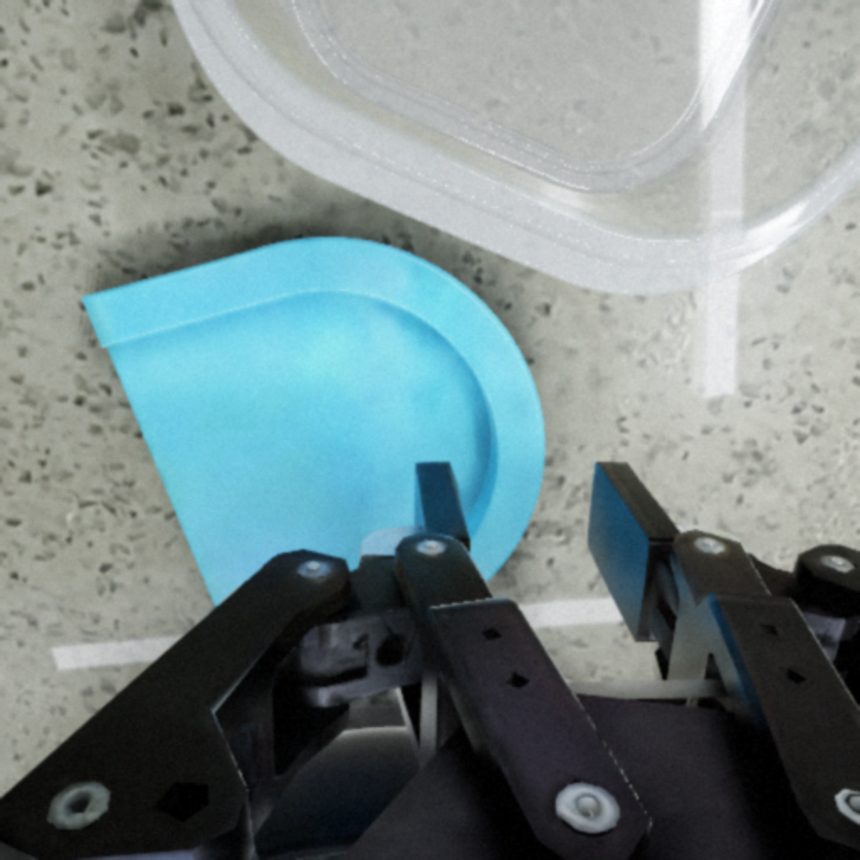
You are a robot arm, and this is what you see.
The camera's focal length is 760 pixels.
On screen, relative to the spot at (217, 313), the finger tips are lower.
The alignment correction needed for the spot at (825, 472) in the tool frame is 94 millimeters right and 11 millimeters down.
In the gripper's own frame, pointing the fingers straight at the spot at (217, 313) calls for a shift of 68 millimeters left and 38 millimeters up.
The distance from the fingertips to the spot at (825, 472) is 101 millimeters.
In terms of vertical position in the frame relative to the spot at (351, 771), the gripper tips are further up.
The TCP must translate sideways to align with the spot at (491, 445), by 1 millimeter left.
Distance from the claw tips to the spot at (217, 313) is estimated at 83 millimeters.
